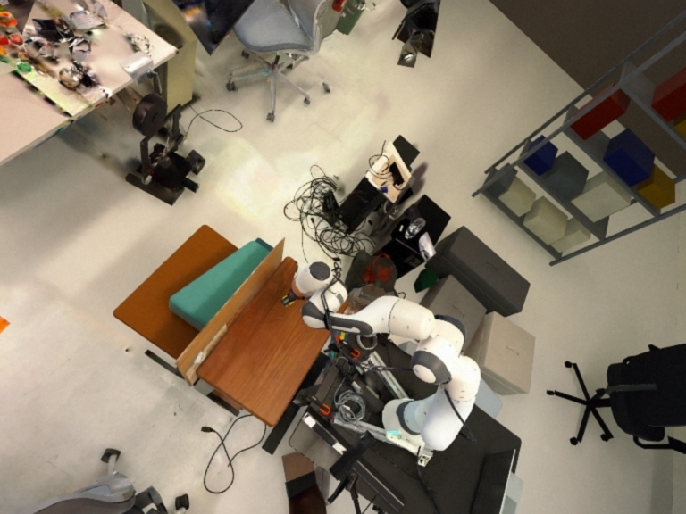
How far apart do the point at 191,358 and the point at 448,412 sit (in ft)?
2.820

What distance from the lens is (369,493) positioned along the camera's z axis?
1437mm

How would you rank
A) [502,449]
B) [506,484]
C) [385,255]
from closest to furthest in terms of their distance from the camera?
[506,484] < [502,449] < [385,255]

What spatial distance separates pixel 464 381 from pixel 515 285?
1.974 metres

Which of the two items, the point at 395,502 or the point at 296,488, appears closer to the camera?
the point at 395,502

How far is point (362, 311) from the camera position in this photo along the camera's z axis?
1130mm

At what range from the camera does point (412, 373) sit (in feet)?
5.637

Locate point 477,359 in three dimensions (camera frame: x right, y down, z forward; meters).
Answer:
(0.920, 0.700, 2.573)

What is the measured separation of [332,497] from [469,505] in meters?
0.686

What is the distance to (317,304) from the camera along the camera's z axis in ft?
3.935

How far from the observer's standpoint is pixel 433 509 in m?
1.511

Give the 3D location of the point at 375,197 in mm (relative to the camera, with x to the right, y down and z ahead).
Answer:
(205, -374, 2366)

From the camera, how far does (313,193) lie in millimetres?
2769

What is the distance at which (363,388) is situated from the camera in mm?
1548

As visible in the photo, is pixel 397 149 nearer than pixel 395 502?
No

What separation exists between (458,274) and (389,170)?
0.952m

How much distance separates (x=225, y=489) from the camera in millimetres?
1847

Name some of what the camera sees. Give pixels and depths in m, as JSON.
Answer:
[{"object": "grey swivel chair", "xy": [247, 36], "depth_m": 2.533}, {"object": "thin upright board", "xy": [242, 294], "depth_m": 1.405}]
